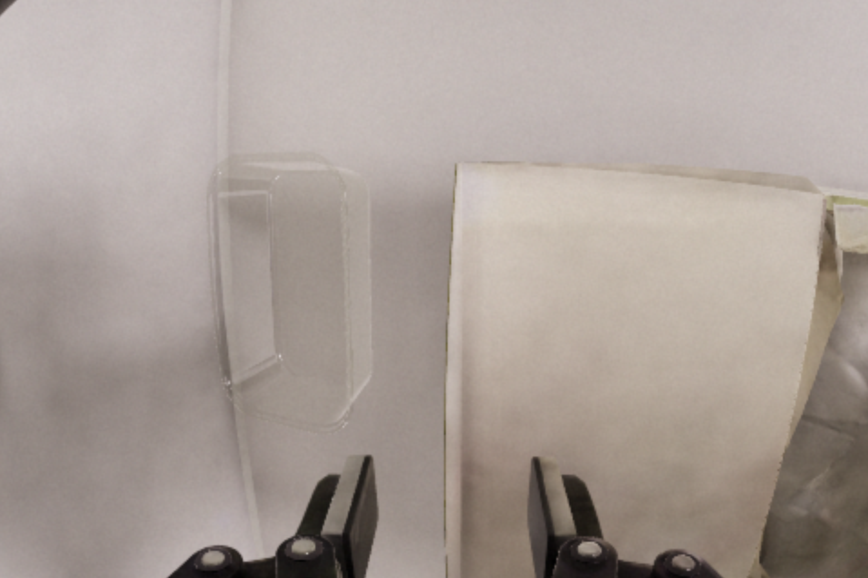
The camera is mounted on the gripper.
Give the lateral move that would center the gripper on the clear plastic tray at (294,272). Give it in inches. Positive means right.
-5
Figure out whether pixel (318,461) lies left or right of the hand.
left
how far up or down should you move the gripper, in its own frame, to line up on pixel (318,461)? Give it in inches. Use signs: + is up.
-6
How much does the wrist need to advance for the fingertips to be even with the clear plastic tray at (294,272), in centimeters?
27
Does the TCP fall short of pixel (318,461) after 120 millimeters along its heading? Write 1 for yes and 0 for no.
1
